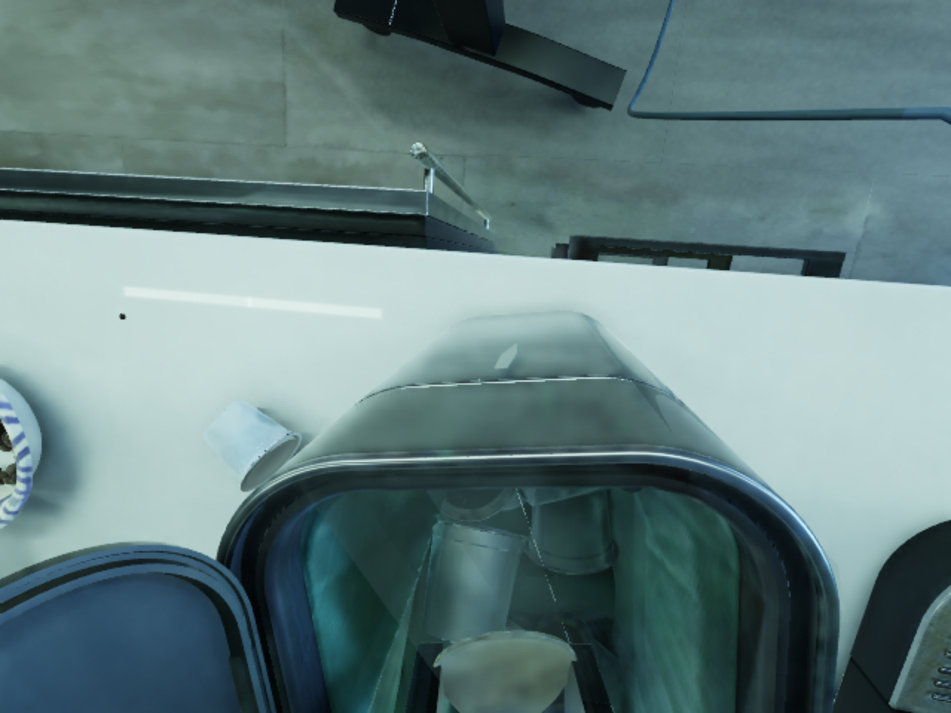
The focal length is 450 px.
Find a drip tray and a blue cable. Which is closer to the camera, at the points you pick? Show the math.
Drip tray: pixel (913, 577), depth ≈ 27.3 cm
Blue cable: pixel (846, 113), depth ≈ 38.5 cm
Comparison: 27.3 < 38.5
Closer to the camera: drip tray
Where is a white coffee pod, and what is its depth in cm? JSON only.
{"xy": [239, 428], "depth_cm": 29.0}
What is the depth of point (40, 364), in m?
0.340
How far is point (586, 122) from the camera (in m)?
1.031
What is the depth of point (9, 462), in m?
0.363
